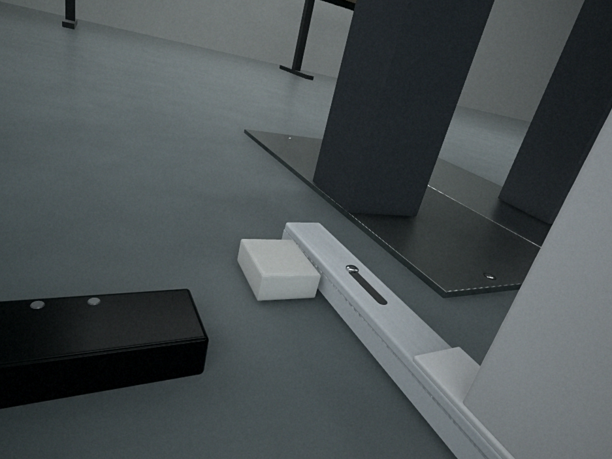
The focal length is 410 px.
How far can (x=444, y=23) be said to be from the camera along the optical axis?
565mm

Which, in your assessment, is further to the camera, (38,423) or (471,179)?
(471,179)

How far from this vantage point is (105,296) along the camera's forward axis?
299mm

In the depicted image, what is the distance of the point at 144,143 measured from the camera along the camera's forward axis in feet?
2.546

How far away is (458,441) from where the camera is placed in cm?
26.7

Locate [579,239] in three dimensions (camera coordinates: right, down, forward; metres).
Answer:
(0.138, 0.005, 0.207)

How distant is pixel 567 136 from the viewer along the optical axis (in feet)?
2.752

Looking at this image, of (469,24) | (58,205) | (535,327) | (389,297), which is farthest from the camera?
(469,24)

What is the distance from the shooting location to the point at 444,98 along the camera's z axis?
62.2 cm

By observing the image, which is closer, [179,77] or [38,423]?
[38,423]

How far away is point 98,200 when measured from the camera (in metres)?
0.517

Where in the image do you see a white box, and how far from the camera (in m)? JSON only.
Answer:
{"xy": [277, 257], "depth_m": 0.419}

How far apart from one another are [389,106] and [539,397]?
45.5 centimetres

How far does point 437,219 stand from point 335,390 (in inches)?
19.31

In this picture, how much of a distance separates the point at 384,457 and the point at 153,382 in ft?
0.533

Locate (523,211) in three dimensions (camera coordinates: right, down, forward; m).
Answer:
(0.494, -0.041, 0.930)

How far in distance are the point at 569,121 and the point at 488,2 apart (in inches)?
15.49

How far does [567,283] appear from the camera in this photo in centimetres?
21.2
